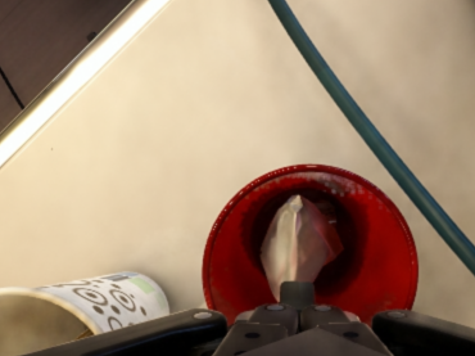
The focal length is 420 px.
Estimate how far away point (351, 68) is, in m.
0.281
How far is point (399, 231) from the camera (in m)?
0.178
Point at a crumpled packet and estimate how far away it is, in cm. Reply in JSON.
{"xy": [288, 249], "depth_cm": 19.8}
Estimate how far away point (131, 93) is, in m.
0.281
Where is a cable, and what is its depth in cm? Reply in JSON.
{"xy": [399, 166], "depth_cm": 19.4}
